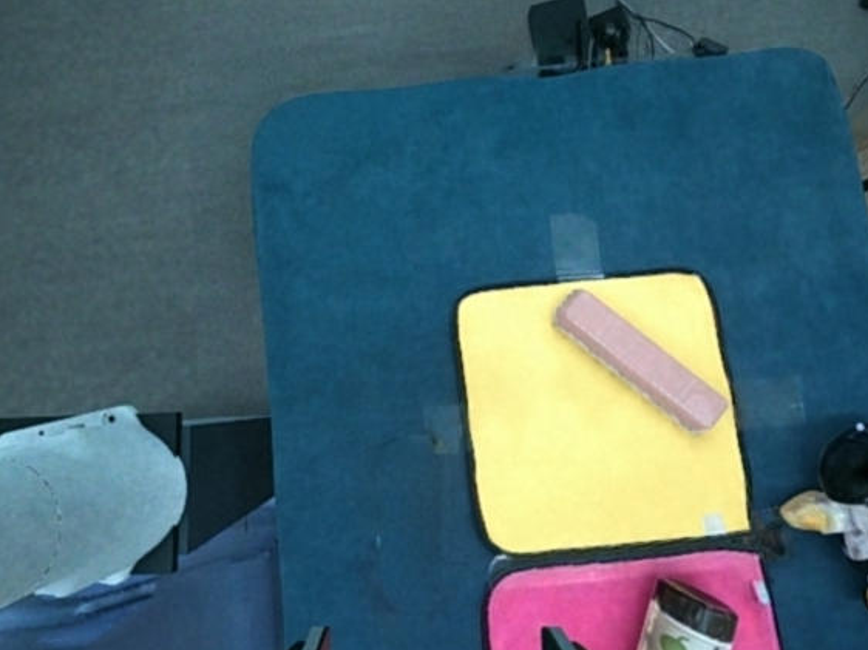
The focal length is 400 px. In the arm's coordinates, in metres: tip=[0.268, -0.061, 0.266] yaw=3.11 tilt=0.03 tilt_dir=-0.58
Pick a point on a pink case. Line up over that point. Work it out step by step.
Pink case: at (681, 402)
Going straight down, the gripper lands at: (424, 493)
Offset right in the image ≈ 0.265 m
Offset up in the image ≈ 0.097 m
Image right, in the arm's axes = (cos(yaw), sin(yaw)) = (cos(3.11), sin(3.11)) = (-1.000, 0.032)
Image up, in the arm's axes = (-sin(yaw), cos(yaw)) = (-0.032, -1.000)
Move = offset right × image right + offset up × image up = 0.265 × (-1.000, 0.032) + 0.097 × (-0.032, -1.000) = (-0.268, -0.089) m
Target = tip + move = (0.268, -0.061) + (-0.268, -0.089) = (0.000, -0.150) m
Distance to move = √((-0.268)² + (-0.089)²) = 0.282 m
Lined up to begin with (within 0.02 m)? 0.282 ≥ 0.02, so no
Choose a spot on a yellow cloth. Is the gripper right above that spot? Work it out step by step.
Yellow cloth: at (538, 497)
Going straight down, the gripper lands at: (424, 493)
Offset right in the image ≈ 0.122 m
Offset up in the image ≈ -0.004 m
Image right, in the arm's axes = (cos(yaw), sin(yaw)) = (cos(3.11), sin(3.11)) = (-1.000, 0.032)
Image up, in the arm's axes = (-sin(yaw), cos(yaw)) = (-0.032, -1.000)
Move = offset right × image right + offset up × image up = 0.122 × (-1.000, 0.032) + (-0.004) × (-0.032, -1.000) = (-0.122, 0.008) m
Target = tip + move = (0.268, -0.061) + (-0.122, 0.008) = (0.146, -0.053) m
Distance to move = √((-0.122)² + 0.008²) = 0.122 m
Lined up (within 0.02 m)? 0.122 ≥ 0.02, so no
